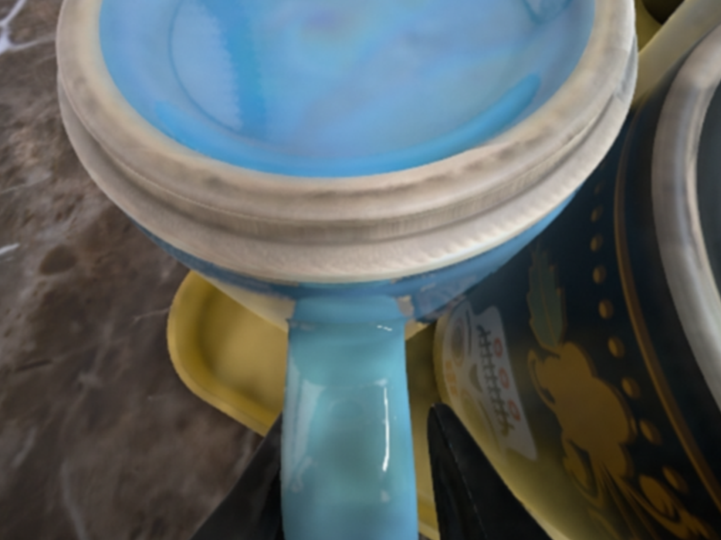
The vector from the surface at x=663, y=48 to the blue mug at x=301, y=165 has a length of 21.9 centimetres.
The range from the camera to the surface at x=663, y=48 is 15.8 centimetres.
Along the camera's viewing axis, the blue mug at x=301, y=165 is 3.6 centimetres out.
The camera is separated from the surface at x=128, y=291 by 15.1 centimetres.
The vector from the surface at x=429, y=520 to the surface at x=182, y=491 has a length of 9.2 centimetres.
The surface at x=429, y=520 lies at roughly 11.2 centimetres from the camera.
